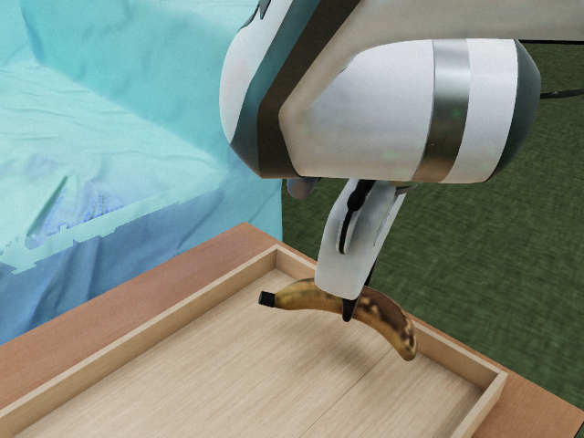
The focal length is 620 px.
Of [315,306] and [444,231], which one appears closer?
[315,306]

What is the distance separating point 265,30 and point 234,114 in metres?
0.075

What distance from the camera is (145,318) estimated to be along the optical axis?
2.198ft

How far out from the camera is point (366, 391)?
0.601 meters

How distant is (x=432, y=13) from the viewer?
18.2cm

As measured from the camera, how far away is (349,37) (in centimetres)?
21.5

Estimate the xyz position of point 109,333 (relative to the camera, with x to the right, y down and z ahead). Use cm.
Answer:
(-19.1, 12.0, 64.7)

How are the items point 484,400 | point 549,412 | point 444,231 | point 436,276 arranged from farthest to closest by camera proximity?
1. point 444,231
2. point 436,276
3. point 549,412
4. point 484,400

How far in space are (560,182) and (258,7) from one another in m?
1.964

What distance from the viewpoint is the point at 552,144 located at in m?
2.298

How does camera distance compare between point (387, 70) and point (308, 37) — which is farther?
point (387, 70)

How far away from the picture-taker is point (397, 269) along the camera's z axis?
155.9cm

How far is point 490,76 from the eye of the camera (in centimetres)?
32.7

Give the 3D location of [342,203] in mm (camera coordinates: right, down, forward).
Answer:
(37, -11, 452)

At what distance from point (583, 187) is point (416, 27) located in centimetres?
205.0

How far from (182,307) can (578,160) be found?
1955 mm

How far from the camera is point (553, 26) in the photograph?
0.171 metres

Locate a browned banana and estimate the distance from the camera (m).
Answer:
(393, 321), 0.575 m
